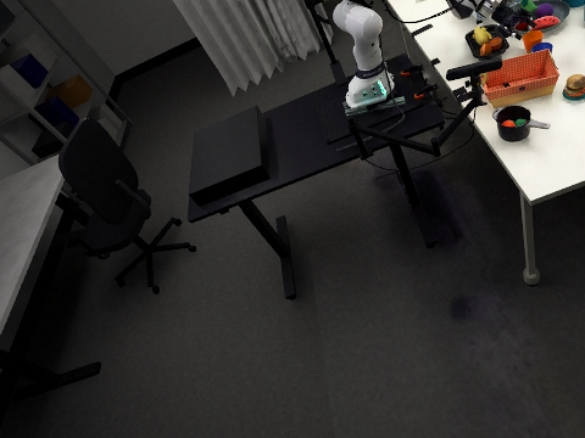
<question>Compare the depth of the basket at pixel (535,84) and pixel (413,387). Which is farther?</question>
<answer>pixel (413,387)</answer>
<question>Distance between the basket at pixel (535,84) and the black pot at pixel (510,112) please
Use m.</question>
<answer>0.15 m</answer>
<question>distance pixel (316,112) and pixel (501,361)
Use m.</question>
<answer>1.42 m</answer>
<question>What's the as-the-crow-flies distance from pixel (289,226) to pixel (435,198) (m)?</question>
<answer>0.96 m</answer>
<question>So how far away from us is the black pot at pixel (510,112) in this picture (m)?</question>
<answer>1.57 m</answer>
